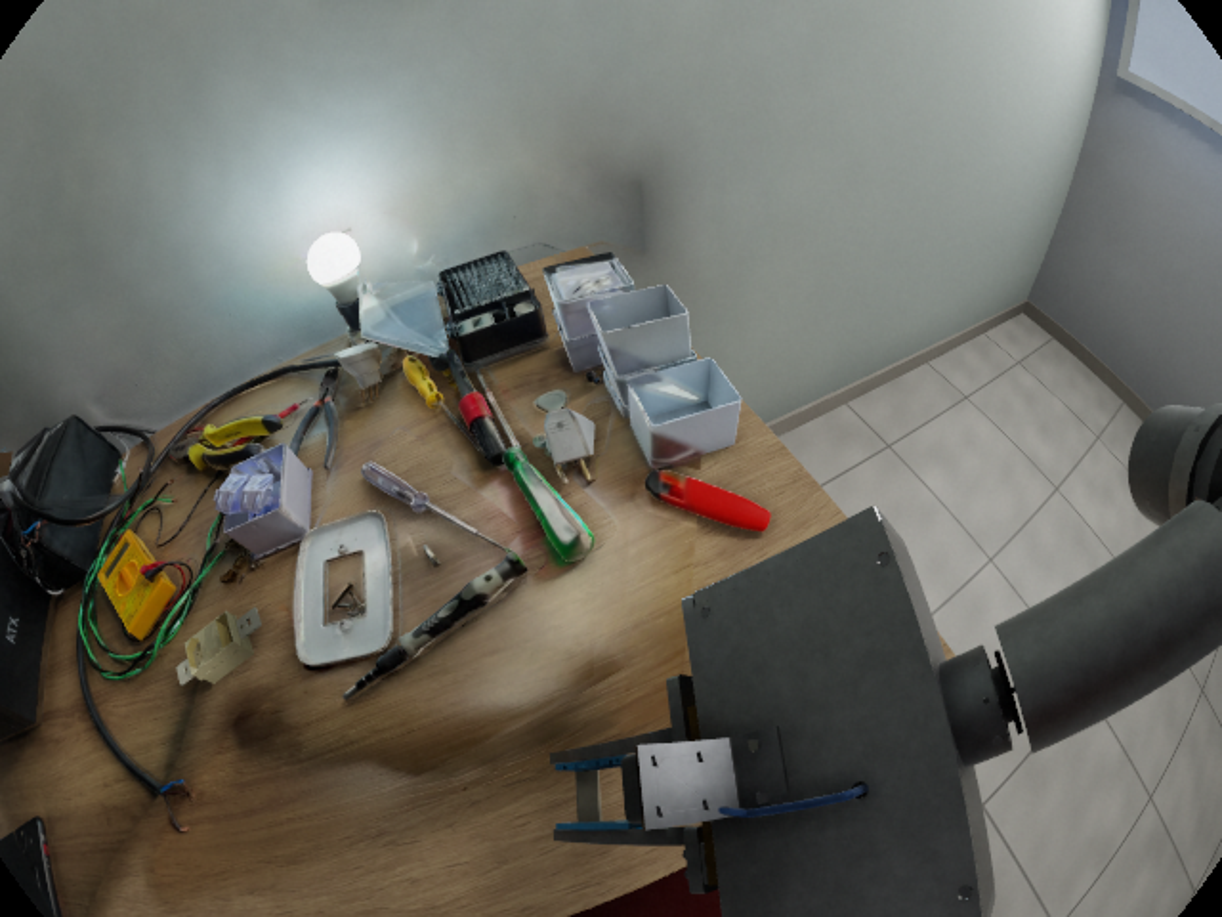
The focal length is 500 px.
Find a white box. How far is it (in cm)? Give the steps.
Position in the image: (625, 341)
Endpoints: (599, 340), (688, 315)
Size in the image = √((688 − 599)² + (340 − 315)²) = 92 px
Actual size ≈ 7.1 cm
Depth = focal length × actual size ÷ size in the image = 500 × 7.1 ÷ 92 = 38.6 cm
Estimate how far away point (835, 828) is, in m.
0.108
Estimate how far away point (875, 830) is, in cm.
10.0
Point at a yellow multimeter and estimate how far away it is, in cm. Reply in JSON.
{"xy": [123, 591], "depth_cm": 32.9}
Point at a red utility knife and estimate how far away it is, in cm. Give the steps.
Position in the image: (732, 503)
Endpoints: (645, 478), (769, 523)
Size in the image = √((769 − 645)² + (523 − 478)²) = 132 px
Actual size ≈ 10.0 cm
Depth = focal length × actual size ÷ size in the image = 500 × 10.0 ÷ 132 = 37.9 cm
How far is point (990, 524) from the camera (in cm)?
111.6
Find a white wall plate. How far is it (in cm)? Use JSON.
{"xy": [338, 646], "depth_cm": 32.1}
